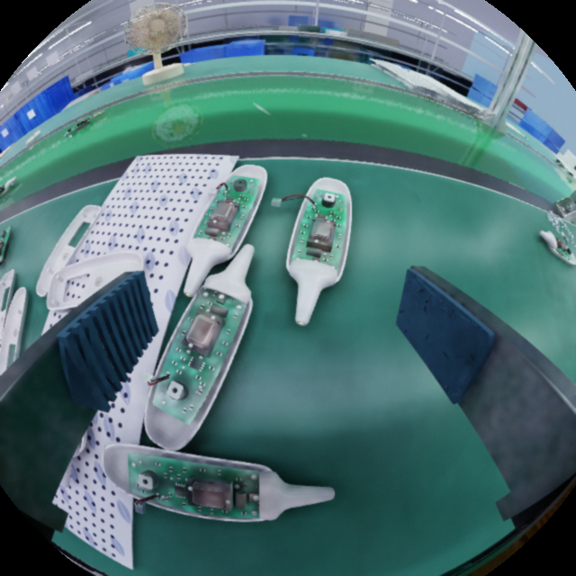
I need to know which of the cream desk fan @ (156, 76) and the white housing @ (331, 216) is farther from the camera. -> Looks like the cream desk fan.
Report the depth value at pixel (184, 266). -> 13.9 centimeters, roughly.
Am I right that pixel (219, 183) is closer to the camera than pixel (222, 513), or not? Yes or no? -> No
